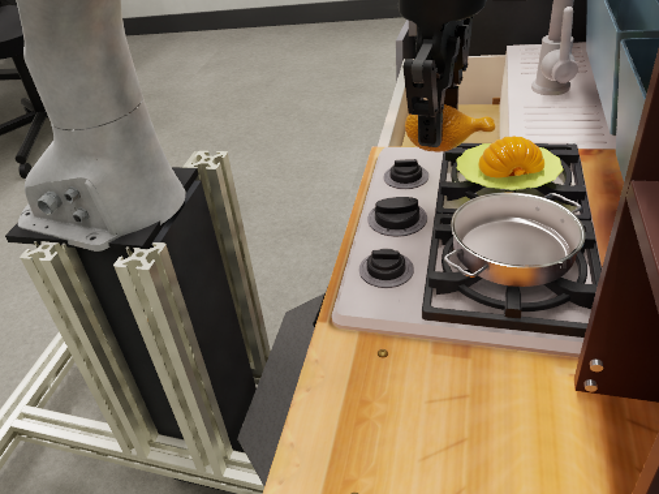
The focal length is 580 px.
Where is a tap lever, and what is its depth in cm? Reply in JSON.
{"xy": [569, 67], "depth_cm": 76.4}
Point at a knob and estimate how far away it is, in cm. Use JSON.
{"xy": [387, 265], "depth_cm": 55.3}
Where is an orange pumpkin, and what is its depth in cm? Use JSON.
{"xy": [518, 153], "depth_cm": 59.7}
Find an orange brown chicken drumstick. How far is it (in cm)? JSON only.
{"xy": [452, 134], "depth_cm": 57.1}
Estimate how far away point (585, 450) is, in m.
0.41
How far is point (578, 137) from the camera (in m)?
0.72
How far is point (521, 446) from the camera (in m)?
0.42
